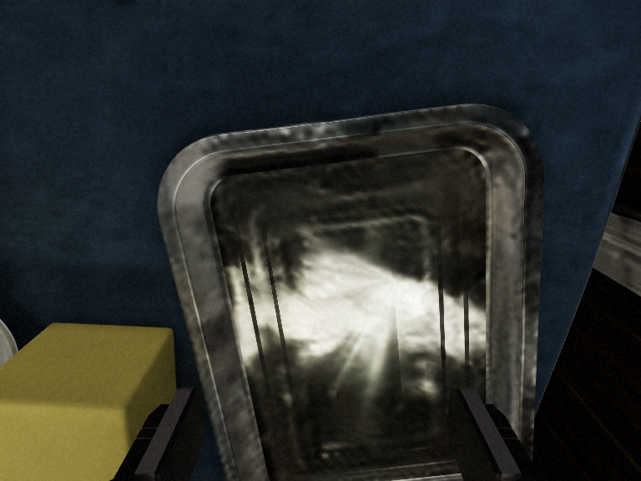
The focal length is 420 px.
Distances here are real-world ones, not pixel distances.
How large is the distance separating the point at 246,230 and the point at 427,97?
0.11 meters

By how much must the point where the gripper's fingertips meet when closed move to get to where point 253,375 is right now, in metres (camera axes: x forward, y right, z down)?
(0.101, -0.042, 0.024)

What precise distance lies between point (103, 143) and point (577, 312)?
43.5 cm

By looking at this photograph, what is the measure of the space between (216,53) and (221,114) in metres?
0.03

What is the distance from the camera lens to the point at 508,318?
0.753 ft

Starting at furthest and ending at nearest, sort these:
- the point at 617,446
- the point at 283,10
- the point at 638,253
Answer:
the point at 617,446 → the point at 638,253 → the point at 283,10

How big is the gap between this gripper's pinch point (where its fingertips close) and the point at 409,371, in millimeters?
114

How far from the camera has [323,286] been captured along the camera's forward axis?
23.3 cm

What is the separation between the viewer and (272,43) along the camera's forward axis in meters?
0.20

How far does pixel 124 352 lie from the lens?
215 mm

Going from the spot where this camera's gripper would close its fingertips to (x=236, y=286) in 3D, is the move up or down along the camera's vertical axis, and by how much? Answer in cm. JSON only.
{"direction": "up", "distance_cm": 3.1}

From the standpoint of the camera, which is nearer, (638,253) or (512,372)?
(512,372)

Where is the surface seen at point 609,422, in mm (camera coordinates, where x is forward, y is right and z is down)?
(395, 273, 171)

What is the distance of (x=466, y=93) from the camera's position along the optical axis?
20.4 cm

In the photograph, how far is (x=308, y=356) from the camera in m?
0.25

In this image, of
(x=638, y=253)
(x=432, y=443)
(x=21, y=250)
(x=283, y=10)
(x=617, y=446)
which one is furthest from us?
(x=617, y=446)

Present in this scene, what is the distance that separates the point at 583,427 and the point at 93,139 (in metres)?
0.52

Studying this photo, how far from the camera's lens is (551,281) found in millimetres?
235

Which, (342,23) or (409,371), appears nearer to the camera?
(342,23)

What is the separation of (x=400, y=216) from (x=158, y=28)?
14.7cm

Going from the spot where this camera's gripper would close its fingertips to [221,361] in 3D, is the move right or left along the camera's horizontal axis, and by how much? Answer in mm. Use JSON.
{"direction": "left", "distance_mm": 58}

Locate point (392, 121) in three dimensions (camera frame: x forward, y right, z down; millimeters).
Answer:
(190, 33, -54)

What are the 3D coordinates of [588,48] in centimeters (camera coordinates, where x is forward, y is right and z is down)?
(19.8, 12.7, -9.1)

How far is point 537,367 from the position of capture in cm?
25.2

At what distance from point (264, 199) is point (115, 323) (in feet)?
0.38

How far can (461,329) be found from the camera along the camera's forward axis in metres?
0.24

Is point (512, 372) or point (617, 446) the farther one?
point (617, 446)
